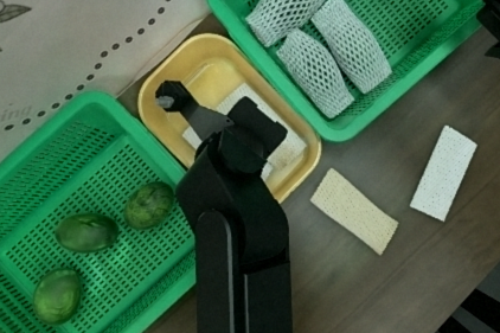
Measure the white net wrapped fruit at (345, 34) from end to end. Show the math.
True size: about 13.7 cm
Endpoints: (324, 3), (378, 83)
Size in the image = sqrt((378 - 324)^2 + (83 - 3)^2) = 97 px
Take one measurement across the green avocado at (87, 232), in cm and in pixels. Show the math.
True size: about 5.6 cm
Endpoints: (87, 212), (87, 253)
Size in the image = 253 - 212 = 41 px
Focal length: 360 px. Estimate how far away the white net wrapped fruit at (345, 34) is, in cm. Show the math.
Depth = focal length * true size / size in the image = 360 * 13.7 / 97 = 50.8 cm
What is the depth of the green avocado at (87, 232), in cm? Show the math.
Depth = focal length * true size / size in the image = 360 * 5.6 / 41 = 49.2 cm
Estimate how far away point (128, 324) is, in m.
0.45
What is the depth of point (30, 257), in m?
0.54
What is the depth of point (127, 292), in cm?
54.3
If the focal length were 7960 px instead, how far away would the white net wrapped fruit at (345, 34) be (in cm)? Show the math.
Depth = focal length * true size / size in the image = 7960 * 13.7 / 97 = 1124.2 cm
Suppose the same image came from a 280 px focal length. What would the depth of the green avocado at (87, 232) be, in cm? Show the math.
Depth = focal length * true size / size in the image = 280 * 5.6 / 41 = 38.2 cm
